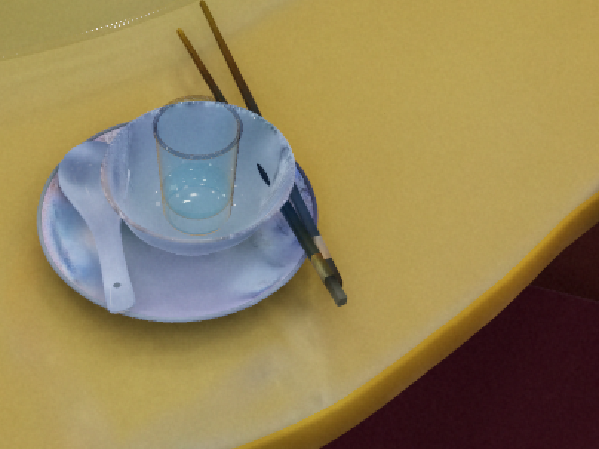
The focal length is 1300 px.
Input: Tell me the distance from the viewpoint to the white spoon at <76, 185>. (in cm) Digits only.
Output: 78.6
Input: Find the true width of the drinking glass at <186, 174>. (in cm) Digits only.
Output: 4.4
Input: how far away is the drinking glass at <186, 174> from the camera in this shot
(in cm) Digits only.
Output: 73.3
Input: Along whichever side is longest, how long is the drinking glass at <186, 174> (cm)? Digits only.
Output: 8.3
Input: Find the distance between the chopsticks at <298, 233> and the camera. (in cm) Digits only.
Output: 75.2
